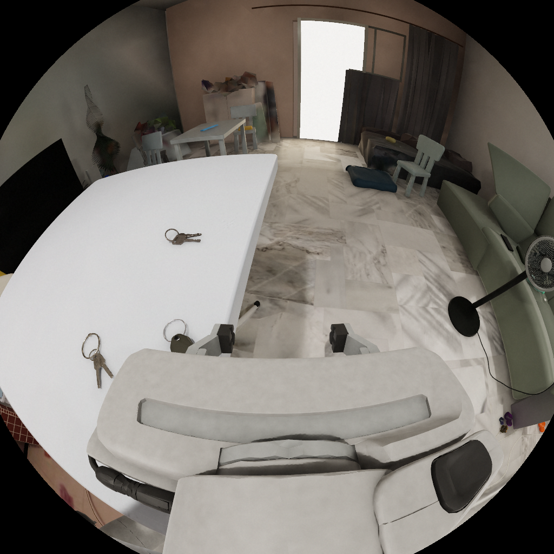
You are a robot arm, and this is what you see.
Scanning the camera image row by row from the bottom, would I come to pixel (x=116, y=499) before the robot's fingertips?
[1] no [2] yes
2
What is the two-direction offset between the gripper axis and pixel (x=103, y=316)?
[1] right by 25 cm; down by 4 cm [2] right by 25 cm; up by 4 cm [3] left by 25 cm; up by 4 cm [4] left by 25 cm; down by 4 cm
4
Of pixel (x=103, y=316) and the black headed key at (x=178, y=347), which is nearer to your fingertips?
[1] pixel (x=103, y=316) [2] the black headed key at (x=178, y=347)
2
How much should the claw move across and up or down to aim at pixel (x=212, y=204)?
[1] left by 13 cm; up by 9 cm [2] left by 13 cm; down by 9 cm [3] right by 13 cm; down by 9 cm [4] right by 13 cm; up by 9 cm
1
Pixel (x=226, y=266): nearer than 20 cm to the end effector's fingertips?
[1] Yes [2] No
1
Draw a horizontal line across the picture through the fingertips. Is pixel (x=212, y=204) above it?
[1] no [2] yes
2
